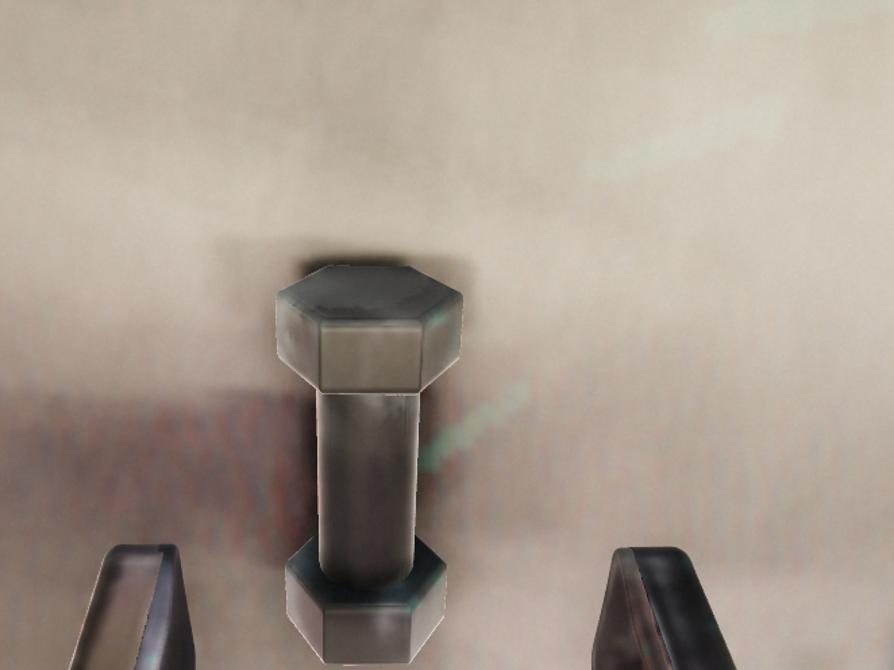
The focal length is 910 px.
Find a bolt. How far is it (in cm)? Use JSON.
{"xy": [392, 316], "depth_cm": 9.9}
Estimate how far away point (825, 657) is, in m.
0.14
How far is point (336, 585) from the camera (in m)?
0.12
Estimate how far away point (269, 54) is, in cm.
10.5
